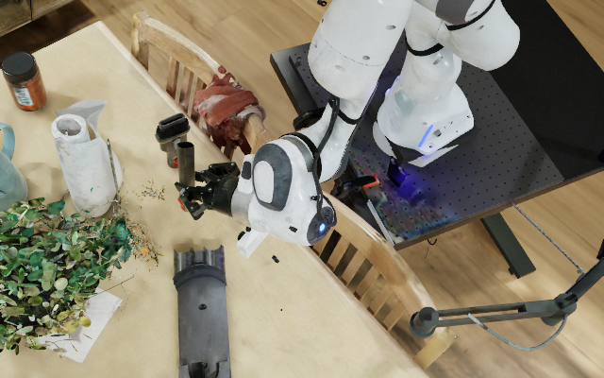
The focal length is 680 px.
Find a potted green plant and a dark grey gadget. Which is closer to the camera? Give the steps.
Potted green plant: pixel (35, 258), depth ≈ 117.6 cm
Dark grey gadget: pixel (213, 350), depth ≈ 131.0 cm
Compare the depths: 117.6 < 131.0
Closer to the camera: potted green plant
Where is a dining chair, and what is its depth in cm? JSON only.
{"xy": [206, 68], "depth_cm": 154.3}
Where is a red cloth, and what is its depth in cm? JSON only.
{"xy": [212, 101], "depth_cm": 149.2}
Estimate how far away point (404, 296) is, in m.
1.36
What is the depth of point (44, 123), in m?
1.53
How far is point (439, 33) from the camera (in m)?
1.23
